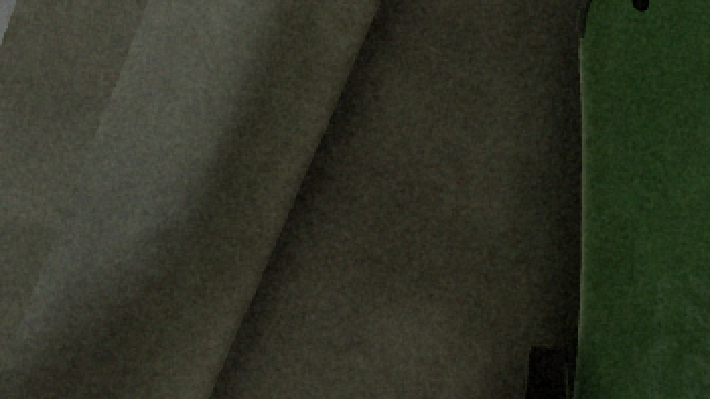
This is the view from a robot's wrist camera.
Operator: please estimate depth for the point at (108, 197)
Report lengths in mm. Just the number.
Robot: 86
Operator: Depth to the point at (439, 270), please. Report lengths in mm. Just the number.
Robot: 173
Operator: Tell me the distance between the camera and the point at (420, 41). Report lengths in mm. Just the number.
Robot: 164
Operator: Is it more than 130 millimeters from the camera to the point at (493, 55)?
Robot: Yep
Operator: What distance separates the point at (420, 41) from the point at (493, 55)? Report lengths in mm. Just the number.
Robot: 16
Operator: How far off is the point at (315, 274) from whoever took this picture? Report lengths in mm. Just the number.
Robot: 180
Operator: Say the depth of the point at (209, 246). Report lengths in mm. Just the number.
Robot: 131
